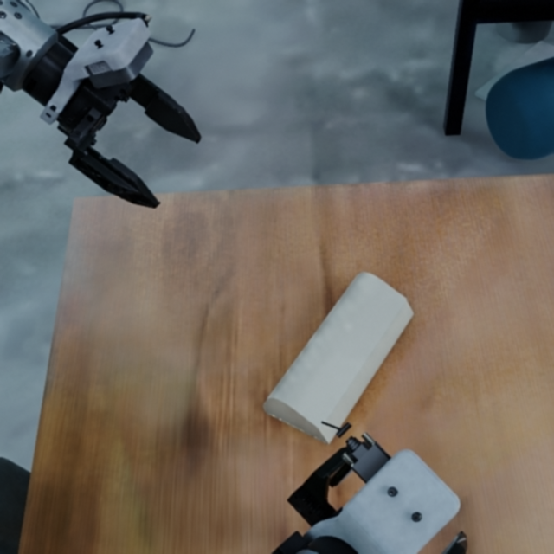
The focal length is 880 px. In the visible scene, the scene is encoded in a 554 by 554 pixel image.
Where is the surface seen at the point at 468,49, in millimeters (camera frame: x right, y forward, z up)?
(431, 1984, 510)

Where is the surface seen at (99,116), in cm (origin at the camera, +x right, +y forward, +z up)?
(-14.1, 70.5, 12.8)

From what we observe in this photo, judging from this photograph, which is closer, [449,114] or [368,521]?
[368,521]

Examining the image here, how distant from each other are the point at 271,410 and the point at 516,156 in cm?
143.4

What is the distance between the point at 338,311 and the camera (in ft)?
2.685

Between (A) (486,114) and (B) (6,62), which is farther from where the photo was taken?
(A) (486,114)

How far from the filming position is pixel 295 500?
602mm

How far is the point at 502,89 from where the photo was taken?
1.997m

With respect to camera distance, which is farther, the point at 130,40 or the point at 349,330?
the point at 349,330

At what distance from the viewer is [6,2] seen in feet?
2.253

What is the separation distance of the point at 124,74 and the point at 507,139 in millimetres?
1534

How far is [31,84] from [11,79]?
2.3 centimetres

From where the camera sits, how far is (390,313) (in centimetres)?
82.9

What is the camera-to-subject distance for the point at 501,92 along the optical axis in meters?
2.001

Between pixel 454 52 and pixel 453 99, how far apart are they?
119 millimetres

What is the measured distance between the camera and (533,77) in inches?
77.37

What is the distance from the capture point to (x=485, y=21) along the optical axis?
6.344 ft
